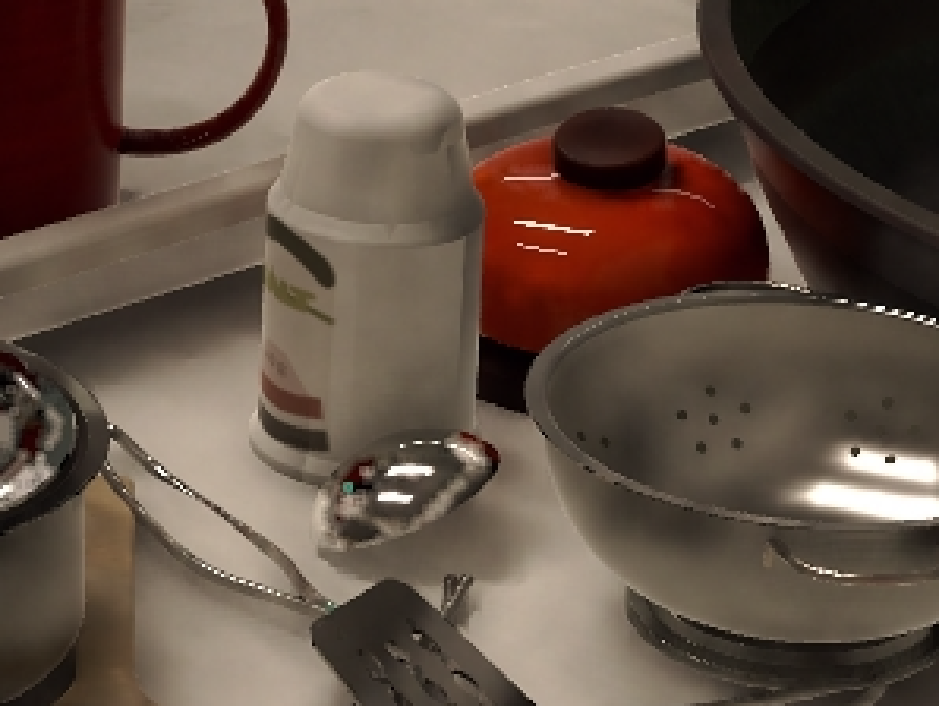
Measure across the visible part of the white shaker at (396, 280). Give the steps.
True size ≈ 3.9 cm
Endpoints: (264, 278), (481, 282)
Size in pixels = √((481 - 264)² + (282 - 278)²) = 217 px
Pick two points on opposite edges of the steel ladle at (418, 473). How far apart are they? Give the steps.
True size ≈ 3.5 cm
Endpoints: (309, 528), (483, 441)
Size in pixels = √((483 - 309)² + (528 - 441)²) = 195 px
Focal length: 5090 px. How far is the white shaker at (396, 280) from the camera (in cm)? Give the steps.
Depth = focal length · true size / size in pixels = 5090 · 3.9 / 217 = 91.5 cm
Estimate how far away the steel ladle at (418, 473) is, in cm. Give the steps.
Depth = focal length · true size / size in pixels = 5090 · 3.5 / 195 = 91.4 cm
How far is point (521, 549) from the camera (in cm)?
91.5
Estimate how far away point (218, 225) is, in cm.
98.3
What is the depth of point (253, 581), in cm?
89.5
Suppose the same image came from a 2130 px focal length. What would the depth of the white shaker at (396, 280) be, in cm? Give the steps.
Depth = focal length · true size / size in pixels = 2130 · 3.9 / 217 = 38.3 cm
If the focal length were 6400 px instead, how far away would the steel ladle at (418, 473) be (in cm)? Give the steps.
Depth = focal length · true size / size in pixels = 6400 · 3.5 / 195 = 114.9 cm
